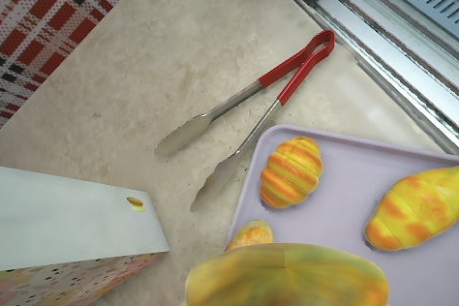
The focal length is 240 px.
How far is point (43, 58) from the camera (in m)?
0.578
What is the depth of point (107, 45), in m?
0.497
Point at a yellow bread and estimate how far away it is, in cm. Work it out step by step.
Location: (442, 195)
Edges: (411, 175), (441, 232)
Apparent size = sqrt((441 - 411)**2 + (232 - 175)**2) = 64 px
Actual size ~ 6.1 cm
Distance = focal length * actual size / apparent size = 240 * 6.1 / 64 = 22.9 cm
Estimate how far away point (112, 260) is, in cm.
27.9
